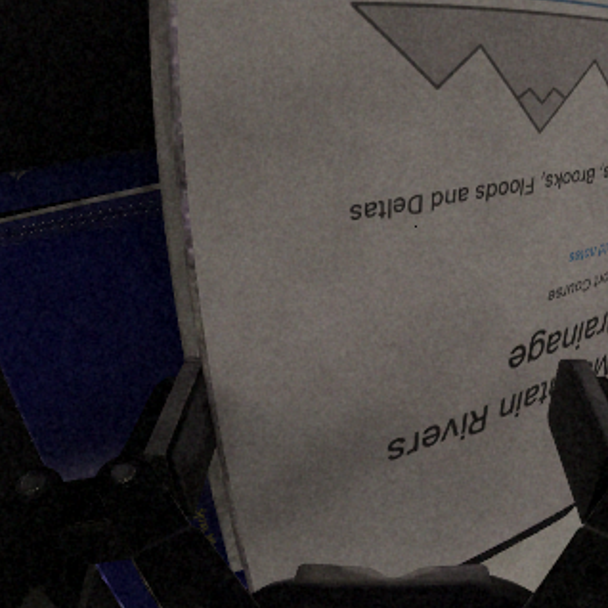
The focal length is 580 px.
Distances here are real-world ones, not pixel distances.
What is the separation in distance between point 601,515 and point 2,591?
4.02 inches

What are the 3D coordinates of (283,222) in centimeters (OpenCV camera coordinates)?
(-0.4, -1.7, 12.4)

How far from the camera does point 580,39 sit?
5.17 inches

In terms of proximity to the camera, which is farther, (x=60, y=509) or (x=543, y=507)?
(x=543, y=507)

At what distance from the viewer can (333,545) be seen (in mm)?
183

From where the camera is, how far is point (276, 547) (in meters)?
0.172

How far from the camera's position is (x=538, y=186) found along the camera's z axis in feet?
0.484

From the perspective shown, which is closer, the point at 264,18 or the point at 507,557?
the point at 264,18

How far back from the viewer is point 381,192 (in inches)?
5.12

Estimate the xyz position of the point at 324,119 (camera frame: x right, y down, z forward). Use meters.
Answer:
(0.004, -0.038, 0.117)

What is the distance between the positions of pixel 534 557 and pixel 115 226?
0.437 meters

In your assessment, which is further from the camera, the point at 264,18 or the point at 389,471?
the point at 389,471

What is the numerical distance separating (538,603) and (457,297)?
0.095 metres

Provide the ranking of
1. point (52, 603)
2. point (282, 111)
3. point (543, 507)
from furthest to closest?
point (543, 507) → point (282, 111) → point (52, 603)

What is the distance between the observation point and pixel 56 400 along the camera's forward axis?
167 millimetres

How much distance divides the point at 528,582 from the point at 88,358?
45.0 cm

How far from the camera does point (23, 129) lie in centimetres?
16.4

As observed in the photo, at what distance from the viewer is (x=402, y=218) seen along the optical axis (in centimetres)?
13.5

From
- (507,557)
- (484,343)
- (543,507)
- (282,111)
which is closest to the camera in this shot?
(282,111)

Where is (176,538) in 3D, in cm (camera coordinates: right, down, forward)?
(-2.1, 3.8, 8.7)

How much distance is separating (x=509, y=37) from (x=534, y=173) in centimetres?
3.9

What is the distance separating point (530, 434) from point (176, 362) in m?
0.127

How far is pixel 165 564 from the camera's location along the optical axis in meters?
0.083
